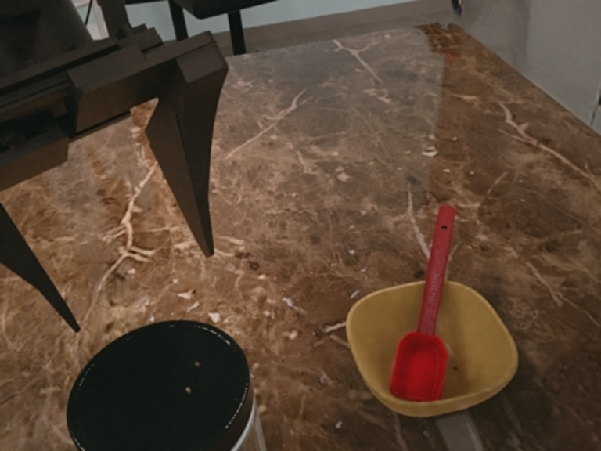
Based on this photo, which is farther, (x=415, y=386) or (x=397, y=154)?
(x=397, y=154)

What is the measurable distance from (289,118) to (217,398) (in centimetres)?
45.2

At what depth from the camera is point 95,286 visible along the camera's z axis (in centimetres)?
48.3

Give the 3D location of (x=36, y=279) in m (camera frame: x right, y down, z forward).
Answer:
(-0.117, 0.024, 0.266)

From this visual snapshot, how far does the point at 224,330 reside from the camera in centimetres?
43.3

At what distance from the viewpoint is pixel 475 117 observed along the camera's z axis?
25.50 inches

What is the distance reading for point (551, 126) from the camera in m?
0.62

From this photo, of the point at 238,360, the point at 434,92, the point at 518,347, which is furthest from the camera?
the point at 434,92

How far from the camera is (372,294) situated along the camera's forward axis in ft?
1.29

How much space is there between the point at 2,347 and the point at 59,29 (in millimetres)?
280

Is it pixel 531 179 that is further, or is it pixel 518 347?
pixel 531 179

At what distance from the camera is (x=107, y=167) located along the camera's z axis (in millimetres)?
629

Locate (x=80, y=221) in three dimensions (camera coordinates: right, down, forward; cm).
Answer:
(-20.2, -0.3, 55.5)

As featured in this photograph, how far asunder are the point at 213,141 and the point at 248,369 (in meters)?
0.41

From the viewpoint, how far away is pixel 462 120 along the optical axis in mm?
645

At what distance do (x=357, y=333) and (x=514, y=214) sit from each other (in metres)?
0.21

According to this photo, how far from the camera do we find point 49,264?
1.672ft
